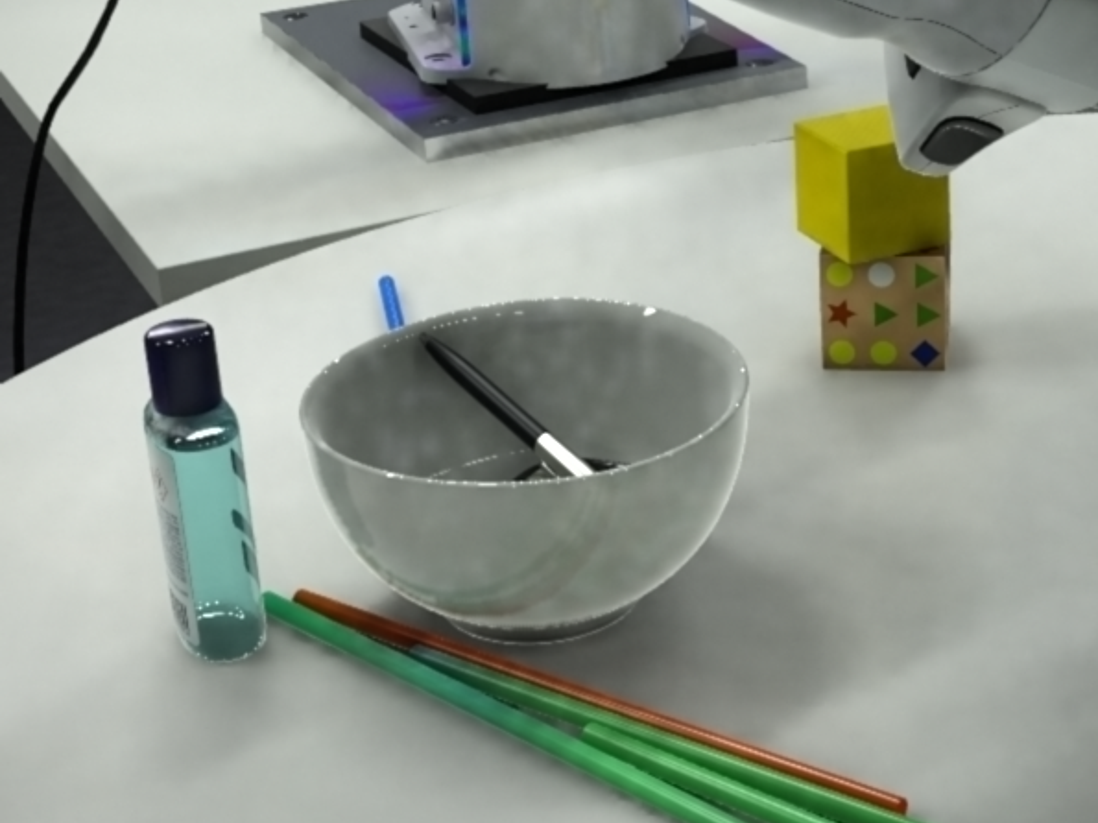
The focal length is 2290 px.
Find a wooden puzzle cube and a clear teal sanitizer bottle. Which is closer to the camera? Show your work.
Wooden puzzle cube: at (907, 288), depth ≈ 97.0 cm
Clear teal sanitizer bottle: at (216, 541), depth ≈ 76.4 cm
Depths: 76.4 < 97.0
Closer to the camera: clear teal sanitizer bottle
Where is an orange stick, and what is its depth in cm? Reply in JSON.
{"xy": [823, 779], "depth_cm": 69.0}
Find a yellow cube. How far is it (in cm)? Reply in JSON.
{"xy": [886, 216], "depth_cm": 95.5}
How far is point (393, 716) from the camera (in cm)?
74.7
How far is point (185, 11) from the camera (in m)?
1.631
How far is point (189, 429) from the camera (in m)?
0.756
